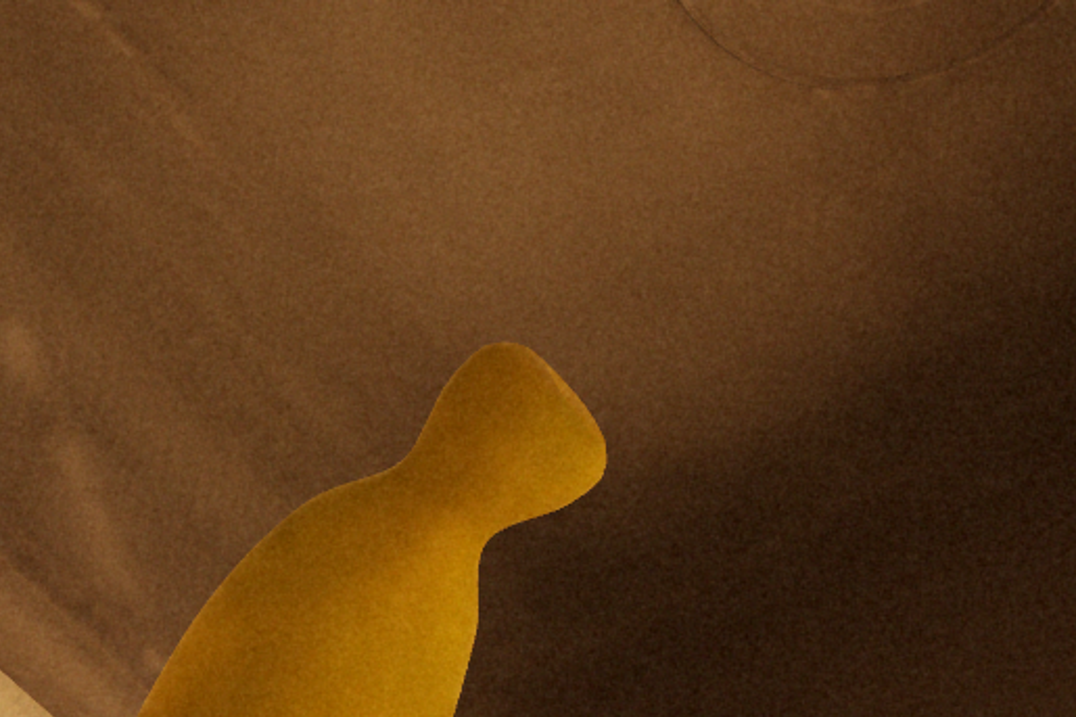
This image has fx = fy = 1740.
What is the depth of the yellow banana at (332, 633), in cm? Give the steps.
True span ≈ 1.6 cm
Edge pixels: (223, 580), (459, 694)
Apparent span = √((459 − 223)² + (694 − 580)²) = 262 px
Depth = focal length × true span / apparent span = 1740 × 1.6 / 262 = 10.6 cm
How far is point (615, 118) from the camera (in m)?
0.231
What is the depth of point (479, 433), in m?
0.102
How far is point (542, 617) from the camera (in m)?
0.272
